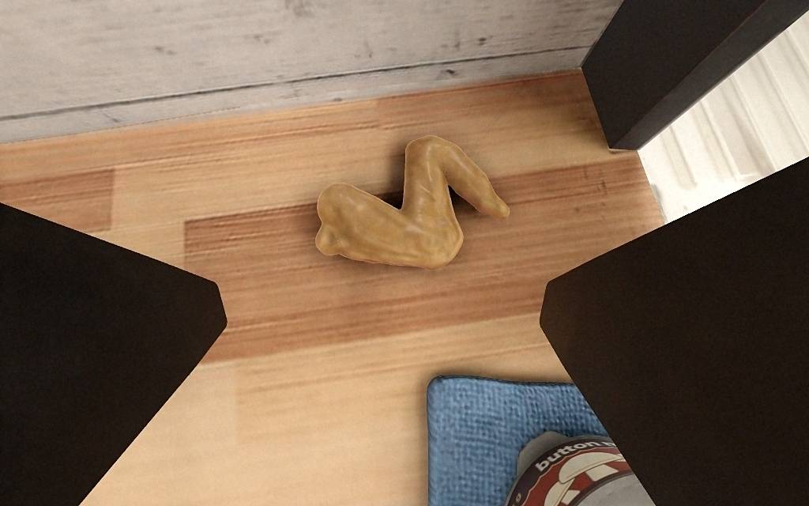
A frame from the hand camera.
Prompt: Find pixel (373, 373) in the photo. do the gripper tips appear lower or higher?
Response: higher

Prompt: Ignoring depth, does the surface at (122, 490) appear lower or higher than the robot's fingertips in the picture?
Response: lower

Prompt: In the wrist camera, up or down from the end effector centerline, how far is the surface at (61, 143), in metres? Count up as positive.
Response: +0.023

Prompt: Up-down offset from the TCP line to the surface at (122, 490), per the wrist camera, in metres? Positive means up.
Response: -0.083

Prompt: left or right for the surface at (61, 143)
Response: left

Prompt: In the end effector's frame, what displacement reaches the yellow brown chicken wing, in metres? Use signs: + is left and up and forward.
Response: (-0.013, +0.001, +0.054)

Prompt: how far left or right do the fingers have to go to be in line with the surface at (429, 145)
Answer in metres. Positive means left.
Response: -0.015

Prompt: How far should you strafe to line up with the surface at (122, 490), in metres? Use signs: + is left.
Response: +0.094

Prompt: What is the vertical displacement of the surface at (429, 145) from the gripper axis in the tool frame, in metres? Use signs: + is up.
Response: +0.024

